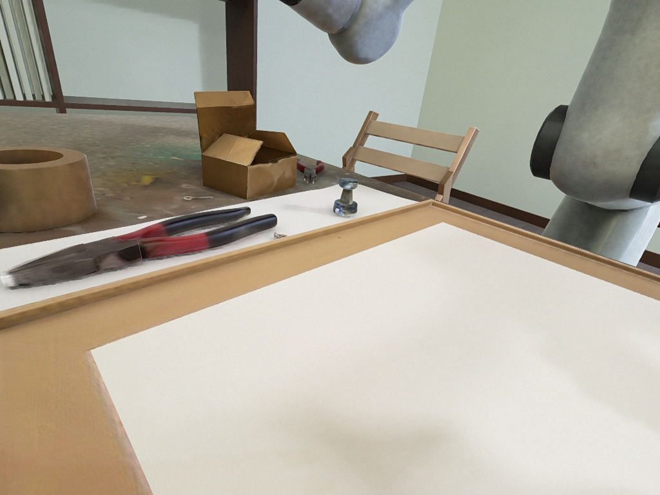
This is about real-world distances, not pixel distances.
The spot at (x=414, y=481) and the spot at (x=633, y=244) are 0.737 m apart.
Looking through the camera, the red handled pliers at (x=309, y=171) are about 0.488 m away.
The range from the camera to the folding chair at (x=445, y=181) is 1.124 m.
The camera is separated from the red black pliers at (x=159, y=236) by 0.259 m.
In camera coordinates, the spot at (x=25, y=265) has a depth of 0.200 m.
